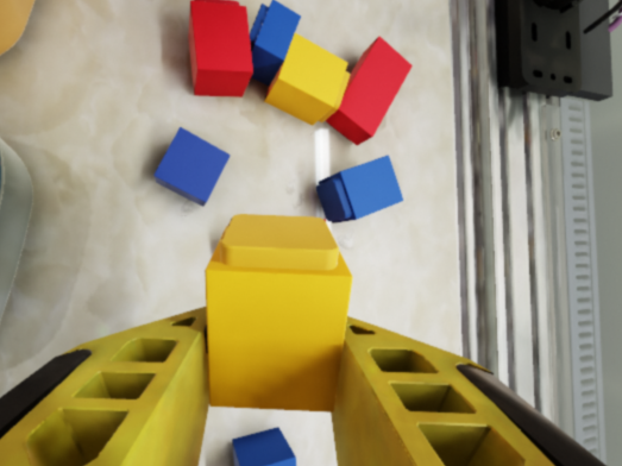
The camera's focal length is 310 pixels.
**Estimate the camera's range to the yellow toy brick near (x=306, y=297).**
Approximately 69 mm.

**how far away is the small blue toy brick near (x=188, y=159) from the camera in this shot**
Maybe 168 mm.

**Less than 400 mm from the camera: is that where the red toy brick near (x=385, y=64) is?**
yes

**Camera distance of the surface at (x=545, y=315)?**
The surface at (x=545, y=315) sits about 319 mm away.

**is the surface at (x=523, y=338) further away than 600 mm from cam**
no

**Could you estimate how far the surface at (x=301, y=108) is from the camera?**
210 mm, roughly.

